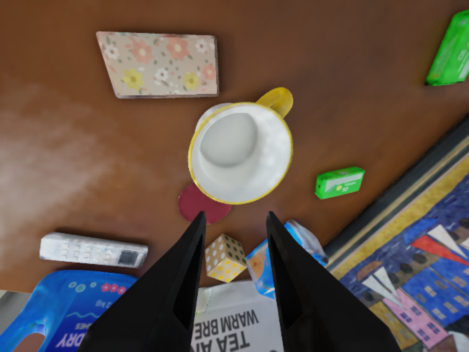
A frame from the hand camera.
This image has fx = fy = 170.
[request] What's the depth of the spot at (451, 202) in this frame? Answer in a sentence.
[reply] The distance from the camera to the spot at (451, 202) is 29.3 centimeters.
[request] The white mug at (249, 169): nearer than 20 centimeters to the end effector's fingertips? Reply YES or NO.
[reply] YES
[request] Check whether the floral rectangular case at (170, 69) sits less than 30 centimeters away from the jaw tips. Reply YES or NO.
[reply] YES
